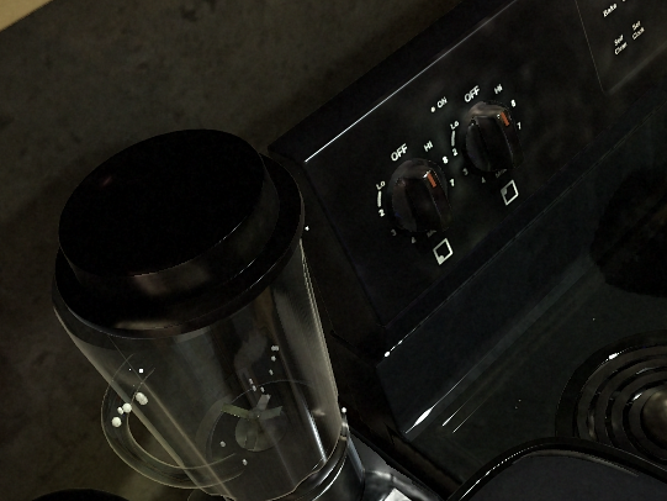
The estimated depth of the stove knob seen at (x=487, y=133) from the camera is 62.1 centimetres.
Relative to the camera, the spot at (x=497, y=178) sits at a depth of 65.3 centimetres.
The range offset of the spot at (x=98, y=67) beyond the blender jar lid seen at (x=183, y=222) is 8.2 centimetres.
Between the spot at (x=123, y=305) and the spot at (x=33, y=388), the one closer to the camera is the spot at (x=123, y=305).
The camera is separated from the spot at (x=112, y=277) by 45.4 centimetres.
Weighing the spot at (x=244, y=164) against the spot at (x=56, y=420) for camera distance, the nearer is the spot at (x=244, y=164).
